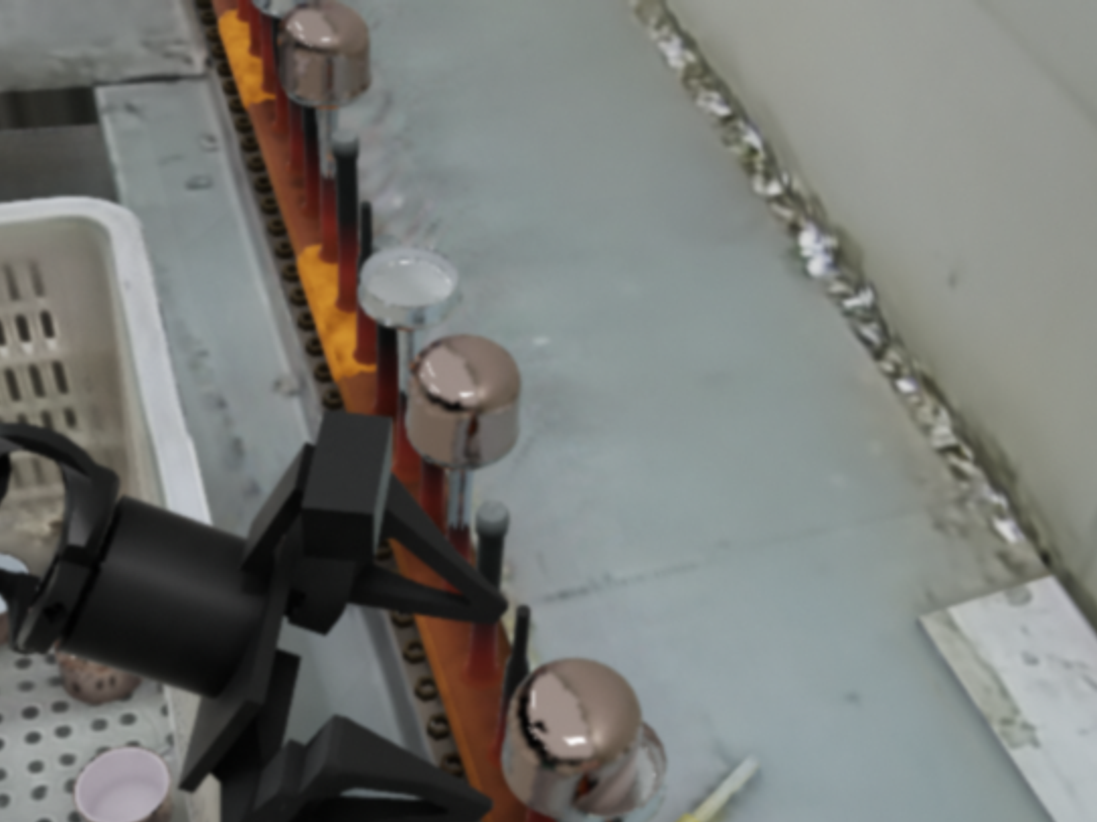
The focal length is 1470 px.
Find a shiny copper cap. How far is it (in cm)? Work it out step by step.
Pixel: (565, 752)
Opposite edges: (571, 658), (571, 805)
Size in the image = 805 - 658 = 147 px
Real size ≈ 5.6 cm
Distance from the camera = focal length · real size / size in the image = 1470 · 5.6 / 147 = 56.0 cm
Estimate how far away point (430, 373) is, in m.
0.683
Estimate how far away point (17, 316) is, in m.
0.884
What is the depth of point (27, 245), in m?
0.856
